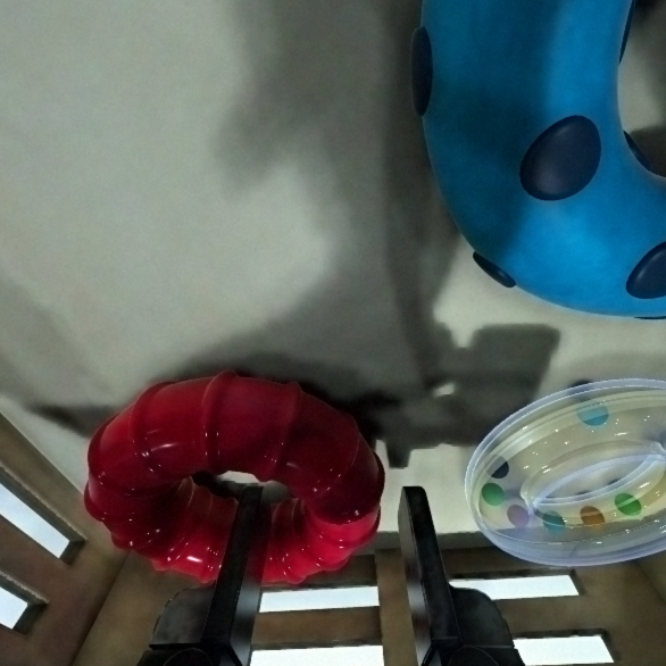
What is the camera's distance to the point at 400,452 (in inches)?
4.60

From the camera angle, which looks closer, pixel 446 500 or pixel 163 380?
pixel 163 380

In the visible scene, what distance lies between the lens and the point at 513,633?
0.416ft

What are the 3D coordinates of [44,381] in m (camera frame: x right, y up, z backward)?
(-0.091, -0.015, -0.102)

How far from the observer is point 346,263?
0.078 m

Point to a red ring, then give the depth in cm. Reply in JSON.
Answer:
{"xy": [172, 446], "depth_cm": 7.9}

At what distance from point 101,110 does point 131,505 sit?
0.099m

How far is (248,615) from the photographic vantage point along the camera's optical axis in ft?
0.274

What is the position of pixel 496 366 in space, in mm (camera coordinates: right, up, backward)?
(50, -10, -94)

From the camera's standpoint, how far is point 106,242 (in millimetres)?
77

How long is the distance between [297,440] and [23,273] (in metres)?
0.082

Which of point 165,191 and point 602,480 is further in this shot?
point 602,480

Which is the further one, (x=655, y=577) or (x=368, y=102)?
(x=655, y=577)

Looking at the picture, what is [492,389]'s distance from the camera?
99mm

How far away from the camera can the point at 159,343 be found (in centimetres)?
9.3

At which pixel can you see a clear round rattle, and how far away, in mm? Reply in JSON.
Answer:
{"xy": [547, 537], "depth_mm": 110}

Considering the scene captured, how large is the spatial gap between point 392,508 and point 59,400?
13.1cm

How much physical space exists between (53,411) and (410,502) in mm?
121

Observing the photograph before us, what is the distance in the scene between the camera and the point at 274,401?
3.29 inches
